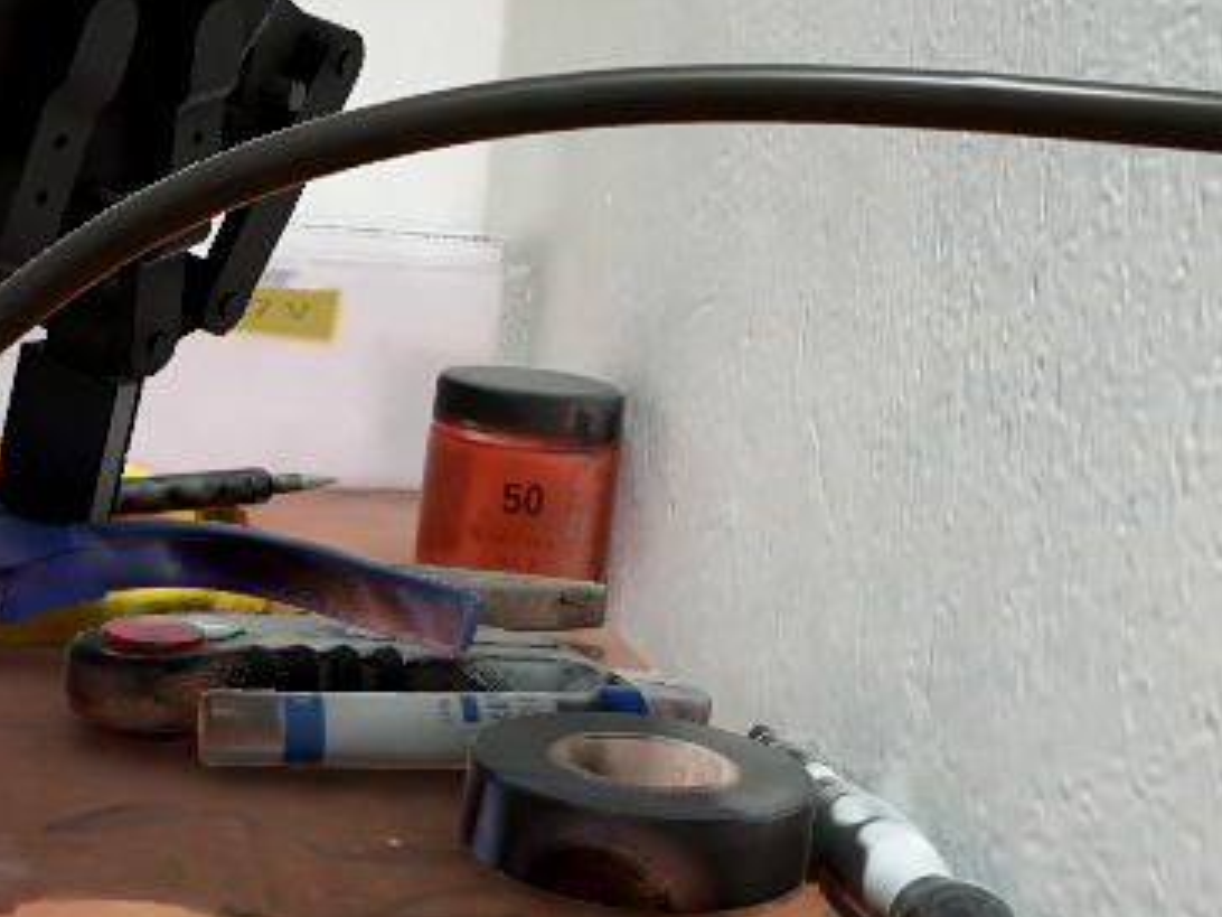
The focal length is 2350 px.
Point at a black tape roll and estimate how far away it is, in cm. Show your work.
Location: (740, 821)
Edge pixels: (463, 790), (812, 834)
Span in pixels = √((812 - 463)² + (834 - 790)²) = 352 px
Real span ≈ 6.9 cm
Depth = focal length · real span / span in pixels = 2350 · 6.9 / 352 = 46.1 cm
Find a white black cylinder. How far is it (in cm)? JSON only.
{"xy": [918, 895], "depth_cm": 41.1}
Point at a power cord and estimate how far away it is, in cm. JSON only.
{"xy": [146, 226], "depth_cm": 22.6}
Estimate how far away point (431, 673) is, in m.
0.531
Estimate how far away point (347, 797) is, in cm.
49.5
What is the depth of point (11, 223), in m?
0.356
